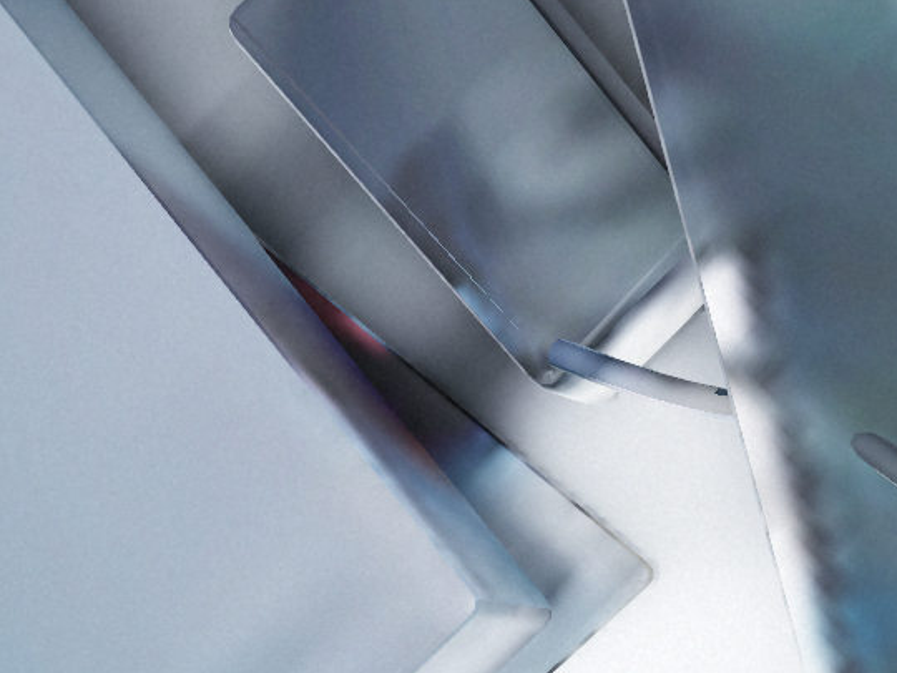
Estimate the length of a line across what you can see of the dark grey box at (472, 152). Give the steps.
Real size ≈ 3.1 cm
Opposite edges: (393, 222), (595, 46)
Apparent size = sqrt((595 - 393)^2 + (222 - 46)^2) = 268 px
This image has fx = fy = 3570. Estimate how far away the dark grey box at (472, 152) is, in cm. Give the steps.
Depth = focal length * real size / apparent size = 3570 * 3.1 / 268 = 41.3 cm
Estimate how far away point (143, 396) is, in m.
0.40
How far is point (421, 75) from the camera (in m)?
0.41
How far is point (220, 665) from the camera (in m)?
0.39
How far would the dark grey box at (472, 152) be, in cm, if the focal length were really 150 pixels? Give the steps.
Depth = focal length * real size / apparent size = 150 * 3.1 / 268 = 1.7 cm
